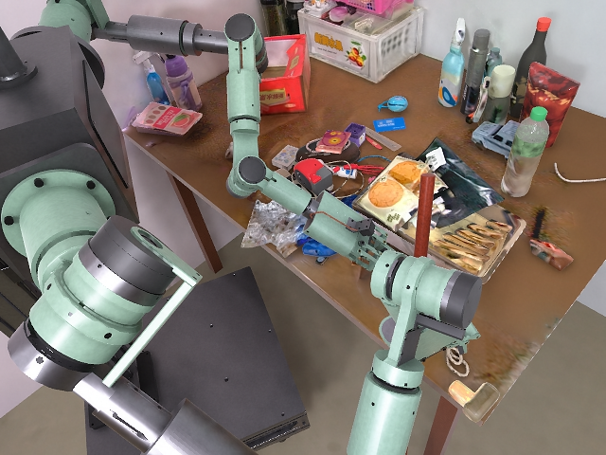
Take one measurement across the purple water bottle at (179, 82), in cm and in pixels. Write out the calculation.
Actual size ≈ 8.3 cm
Opposite edges: (168, 87), (193, 78)
Apparent size = √((193 - 168)² + (87 - 78)²) = 27 px
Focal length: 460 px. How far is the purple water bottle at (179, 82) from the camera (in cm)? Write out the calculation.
Depth = focal length · actual size / apparent size = 460 · 8.3 / 27 = 141.4 cm
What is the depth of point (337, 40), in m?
1.489
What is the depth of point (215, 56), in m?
1.578
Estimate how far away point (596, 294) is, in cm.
165.0
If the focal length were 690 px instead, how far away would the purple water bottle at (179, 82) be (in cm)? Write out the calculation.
Depth = focal length · actual size / apparent size = 690 · 8.3 / 27 = 212.1 cm
